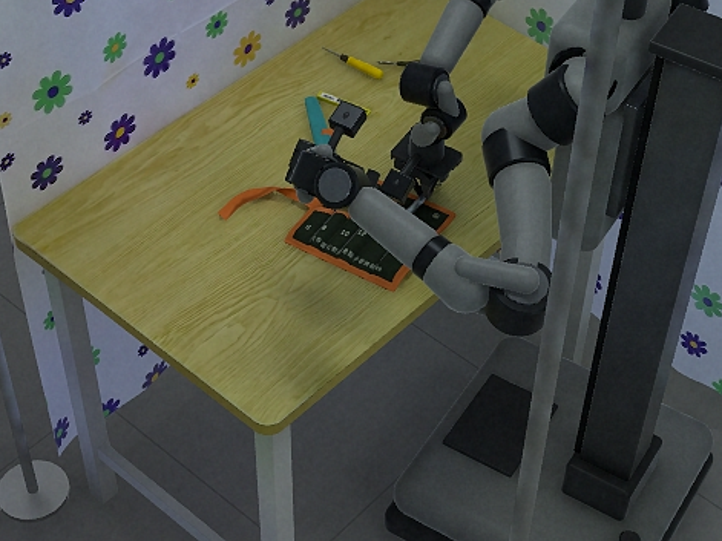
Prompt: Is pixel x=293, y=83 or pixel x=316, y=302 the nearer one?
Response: The nearer one is pixel x=316, y=302.

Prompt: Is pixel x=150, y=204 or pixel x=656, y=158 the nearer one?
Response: The nearer one is pixel x=656, y=158.

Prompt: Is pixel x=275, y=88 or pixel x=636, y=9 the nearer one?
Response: The nearer one is pixel x=636, y=9.

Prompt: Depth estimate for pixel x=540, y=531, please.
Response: Somewhere near 2.67 m.

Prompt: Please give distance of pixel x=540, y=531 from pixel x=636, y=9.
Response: The distance is about 1.06 m.

